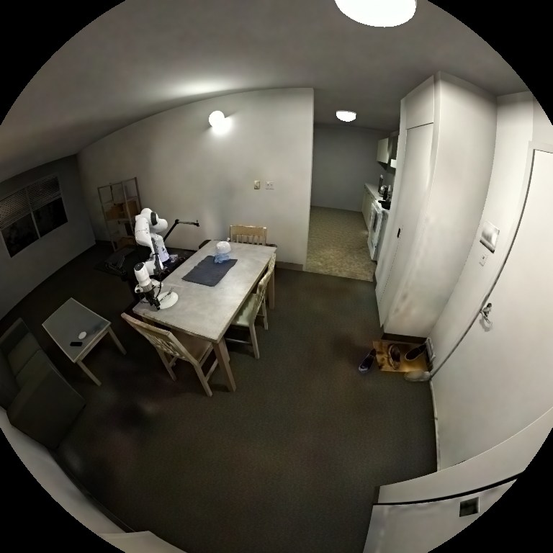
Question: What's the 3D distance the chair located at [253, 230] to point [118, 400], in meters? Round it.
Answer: 2.2 m

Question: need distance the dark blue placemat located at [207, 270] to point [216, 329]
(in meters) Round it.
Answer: 0.7 m

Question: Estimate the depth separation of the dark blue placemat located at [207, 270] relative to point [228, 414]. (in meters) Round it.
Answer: 0.3 m

